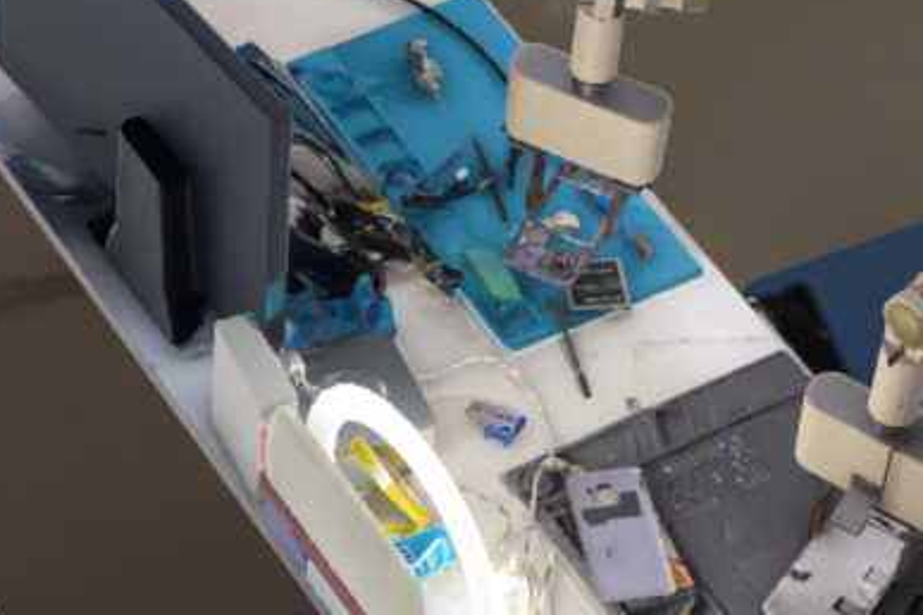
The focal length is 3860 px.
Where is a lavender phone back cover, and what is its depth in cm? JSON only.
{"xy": [630, 554], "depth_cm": 339.3}
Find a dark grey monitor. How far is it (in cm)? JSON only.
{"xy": [77, 1], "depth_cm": 352.3}
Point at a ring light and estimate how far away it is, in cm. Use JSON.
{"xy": [475, 573], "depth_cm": 313.2}
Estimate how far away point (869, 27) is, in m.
5.01
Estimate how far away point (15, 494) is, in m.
4.45
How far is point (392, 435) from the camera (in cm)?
317.2
